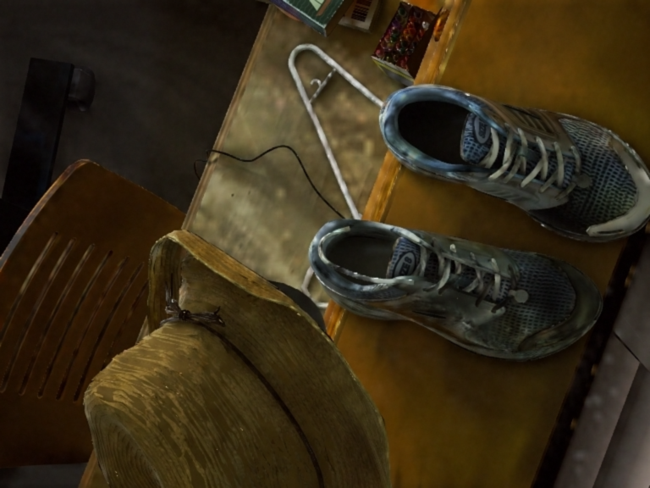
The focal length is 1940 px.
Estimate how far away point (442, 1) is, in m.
2.267
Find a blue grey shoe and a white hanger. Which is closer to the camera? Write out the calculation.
Blue grey shoe: pixel (497, 314), depth ≈ 171.4 cm
White hanger: pixel (341, 184), depth ≈ 225.7 cm
Depths: 171.4 < 225.7
Answer: blue grey shoe
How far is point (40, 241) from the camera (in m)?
2.312
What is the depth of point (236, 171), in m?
2.296
